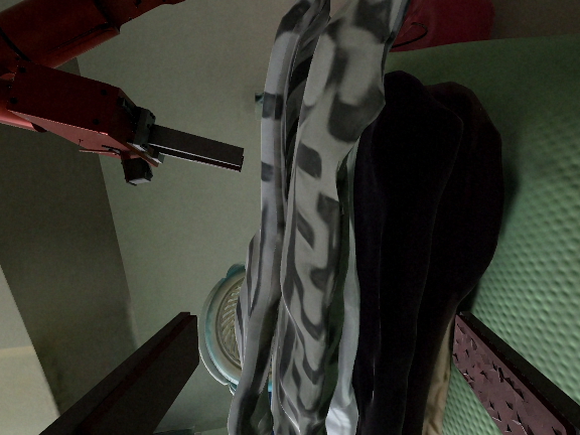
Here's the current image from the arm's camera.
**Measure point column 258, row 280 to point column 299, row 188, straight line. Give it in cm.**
About 7.4 centimeters, straight-line.

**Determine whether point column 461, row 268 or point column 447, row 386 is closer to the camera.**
Point column 461, row 268 sits closer.

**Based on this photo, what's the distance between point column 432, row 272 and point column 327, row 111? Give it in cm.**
Just about 15.3 centimeters.

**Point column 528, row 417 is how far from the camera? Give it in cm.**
6.9 centimeters.

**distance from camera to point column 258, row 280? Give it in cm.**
Its depth is about 19.2 centimeters.

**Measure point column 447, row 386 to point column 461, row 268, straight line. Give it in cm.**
Roughly 11.6 centimeters.

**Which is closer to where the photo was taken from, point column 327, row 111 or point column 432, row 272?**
I'd say point column 327, row 111.

